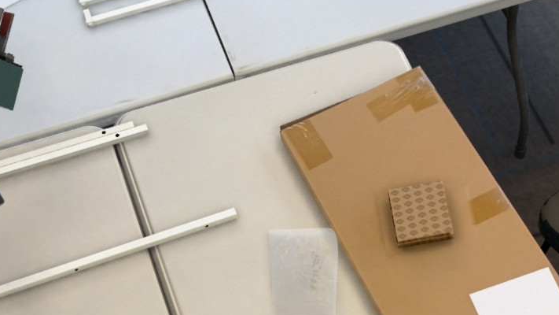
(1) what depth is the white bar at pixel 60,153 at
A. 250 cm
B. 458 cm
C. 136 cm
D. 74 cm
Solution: A
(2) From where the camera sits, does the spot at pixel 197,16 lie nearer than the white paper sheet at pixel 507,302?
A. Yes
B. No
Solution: B
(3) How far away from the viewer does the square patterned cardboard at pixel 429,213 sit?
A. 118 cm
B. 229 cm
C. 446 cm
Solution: B
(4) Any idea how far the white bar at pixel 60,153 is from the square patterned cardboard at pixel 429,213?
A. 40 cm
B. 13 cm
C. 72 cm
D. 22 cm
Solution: C
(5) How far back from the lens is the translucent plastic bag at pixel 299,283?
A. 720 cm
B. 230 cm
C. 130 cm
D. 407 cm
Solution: B
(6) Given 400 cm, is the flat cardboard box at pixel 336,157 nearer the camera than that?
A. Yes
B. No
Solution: A
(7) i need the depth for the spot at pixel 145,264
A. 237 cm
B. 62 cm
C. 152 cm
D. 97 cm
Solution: A
